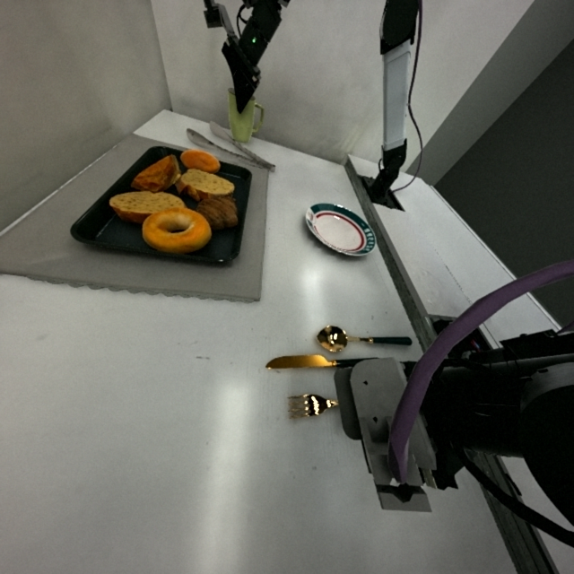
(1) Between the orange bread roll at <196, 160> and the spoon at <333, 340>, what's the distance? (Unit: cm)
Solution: 49.7 centimetres
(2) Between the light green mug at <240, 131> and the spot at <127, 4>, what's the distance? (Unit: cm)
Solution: 32.2 centimetres
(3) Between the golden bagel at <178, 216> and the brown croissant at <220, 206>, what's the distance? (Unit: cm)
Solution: 8.1 centimetres
